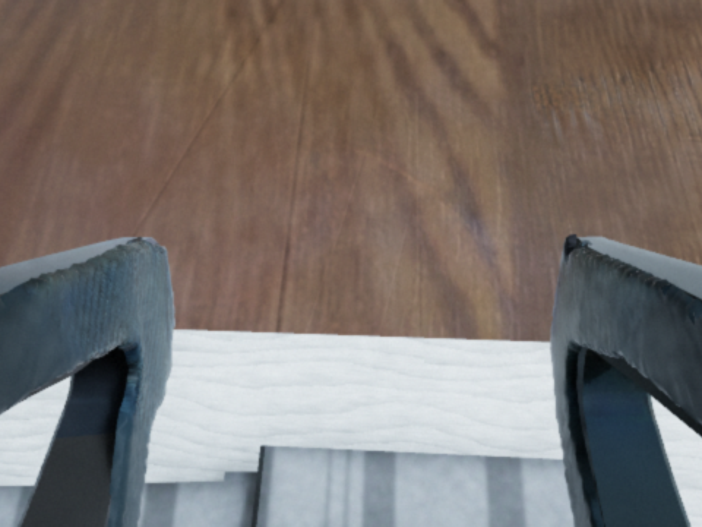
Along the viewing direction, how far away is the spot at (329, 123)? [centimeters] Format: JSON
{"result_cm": 45.8}
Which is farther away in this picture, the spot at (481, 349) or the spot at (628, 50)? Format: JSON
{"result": "spot at (628, 50)"}
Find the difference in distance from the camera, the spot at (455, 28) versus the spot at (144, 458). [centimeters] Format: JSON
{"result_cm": 40.3}
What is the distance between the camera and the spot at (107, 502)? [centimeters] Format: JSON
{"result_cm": 9.6}
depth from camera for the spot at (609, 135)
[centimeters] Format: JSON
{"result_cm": 45.8}
